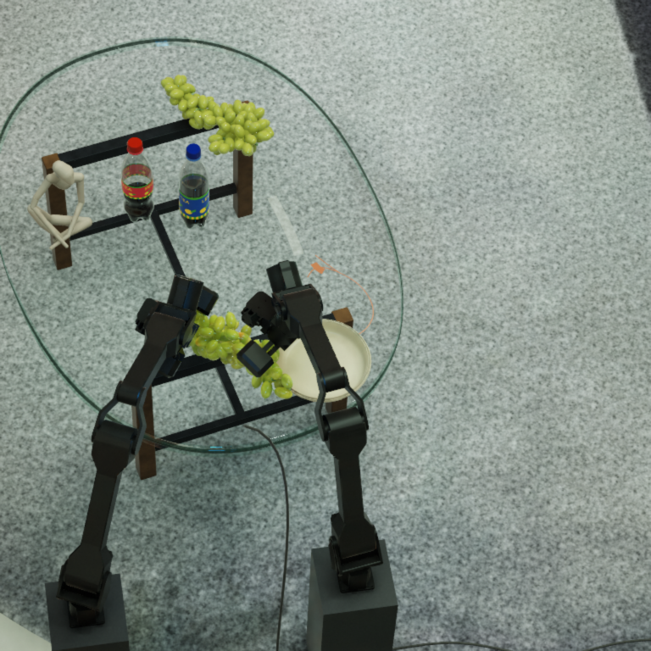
Prompt: What's the distance to the beige figure ornament at x=59, y=176 from the camera position? Use metres.
Response: Around 4.47 m

Prompt: How far into the scene is the clear bottle at x=135, y=206, counting from the camera? Use metres.
Response: Around 4.60 m

Prompt: Checking: how far is point x=605, y=155 from my camera right now? Use metres.
Response: Around 5.29 m

Prompt: Find the depth of point x=151, y=12. Use metres.
Response: Around 5.49 m

Prompt: How much distance separates the camera from point x=156, y=569? Use metres.
Response: Around 4.63 m

Prompt: How much distance separates the camera from point x=356, y=455? Use metres.
Response: Around 4.00 m

Prompt: I need the actual distance from the beige figure ornament at x=59, y=176 to the clear bottle at x=135, y=206, not the on-screen one. Use metres.
Response: Around 0.20 m

